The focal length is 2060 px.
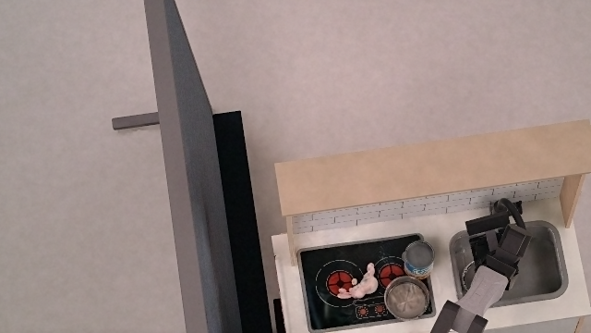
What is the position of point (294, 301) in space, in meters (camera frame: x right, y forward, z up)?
(-0.003, 4.476, -0.291)

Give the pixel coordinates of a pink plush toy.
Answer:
(371,285)

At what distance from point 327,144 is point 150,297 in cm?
60.7

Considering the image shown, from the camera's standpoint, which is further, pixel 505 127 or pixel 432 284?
pixel 505 127

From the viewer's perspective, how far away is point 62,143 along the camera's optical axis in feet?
17.569

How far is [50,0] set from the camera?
550.5cm

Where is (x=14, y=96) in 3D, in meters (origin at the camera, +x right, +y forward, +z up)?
(-0.736, 5.406, 0.183)

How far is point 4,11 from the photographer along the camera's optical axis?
549.6 centimetres

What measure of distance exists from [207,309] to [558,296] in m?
0.773

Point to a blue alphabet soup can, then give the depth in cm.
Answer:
(408,269), 444.9 cm

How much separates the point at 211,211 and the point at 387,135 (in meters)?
0.698

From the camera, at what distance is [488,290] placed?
4120mm

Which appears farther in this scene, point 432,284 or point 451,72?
point 451,72

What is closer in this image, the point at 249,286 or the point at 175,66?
the point at 175,66

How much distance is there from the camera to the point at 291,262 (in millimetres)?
4476

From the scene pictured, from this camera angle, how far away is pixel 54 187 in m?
5.312

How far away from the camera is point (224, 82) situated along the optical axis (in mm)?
5407

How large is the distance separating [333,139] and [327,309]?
958mm

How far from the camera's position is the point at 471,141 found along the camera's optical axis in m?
4.137

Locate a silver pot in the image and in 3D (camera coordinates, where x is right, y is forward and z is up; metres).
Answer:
(398, 298), at (0.223, 4.467, -0.285)
